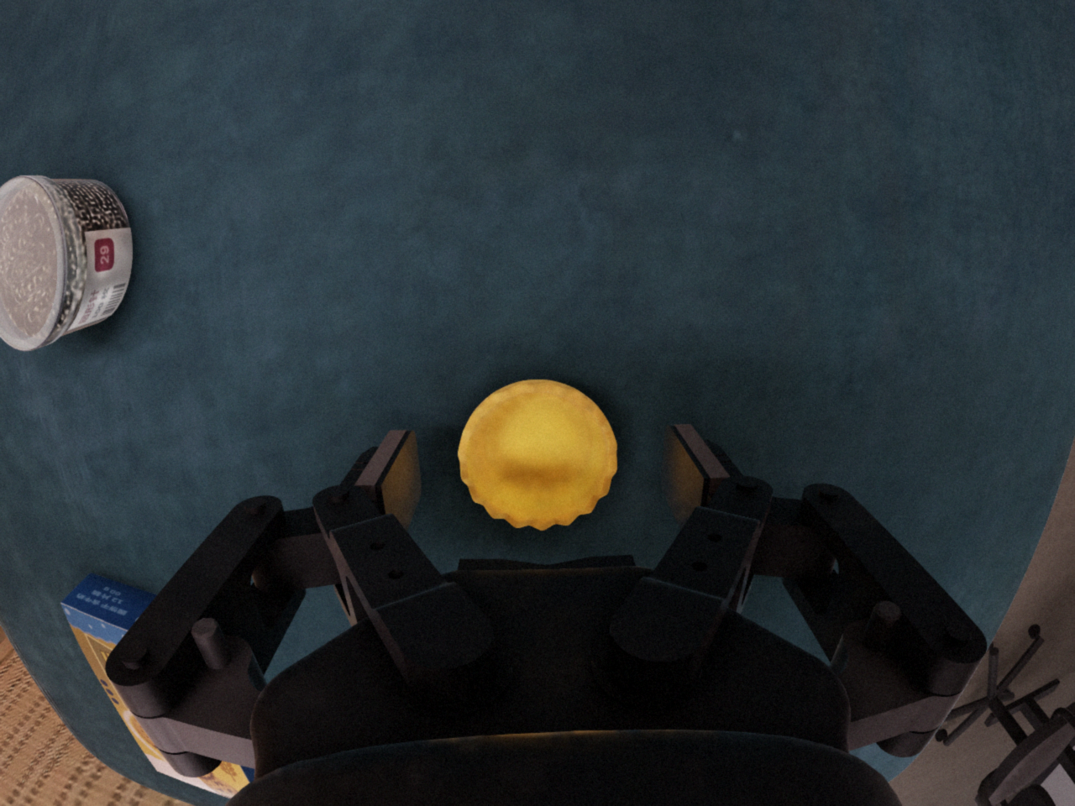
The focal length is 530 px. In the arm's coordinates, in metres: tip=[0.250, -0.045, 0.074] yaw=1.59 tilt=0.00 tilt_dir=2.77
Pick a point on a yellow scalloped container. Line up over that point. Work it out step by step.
Yellow scalloped container: at (517, 469)
Going straight down, the gripper lands at: (539, 436)
Offset right in the image ≈ -0.008 m
Offset up in the image ≈ -0.012 m
Image right, in the arm's axes = (cos(yaw), sin(yaw)) = (cos(1.59), sin(1.59)) = (-0.019, 1.000)
Image up, in the arm's axes = (-sin(yaw), cos(yaw)) = (-1.000, -0.019)
Move = offset right × image right + offset up × image up = -0.008 × (-0.019, 1.000) + (-0.012) × (-1.000, -0.019) = (0.012, -0.008) m
Target = tip + move = (0.250, -0.045) + (0.012, -0.008) = (0.262, -0.053) m
Length of the move = √(0.012² + (-0.008)²) = 0.014 m
Lined up already (within 0.02 m)? 0.014 < 0.02, so yes
